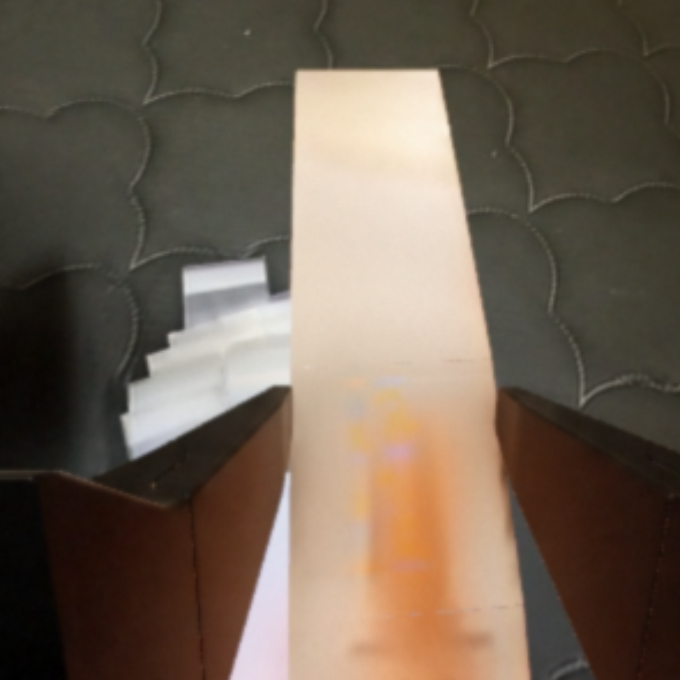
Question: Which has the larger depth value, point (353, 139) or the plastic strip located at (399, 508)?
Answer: Point (353, 139).

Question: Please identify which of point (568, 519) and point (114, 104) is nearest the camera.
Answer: Point (568, 519).

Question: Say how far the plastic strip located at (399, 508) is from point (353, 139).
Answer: Roughly 9.8 cm.

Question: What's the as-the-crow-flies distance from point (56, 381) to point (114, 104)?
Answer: Roughly 17.6 cm.

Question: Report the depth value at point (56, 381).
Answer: Roughly 25.8 cm.

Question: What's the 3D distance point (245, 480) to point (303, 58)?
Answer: Roughly 32.5 cm.

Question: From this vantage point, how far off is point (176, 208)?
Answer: Roughly 28.7 cm.

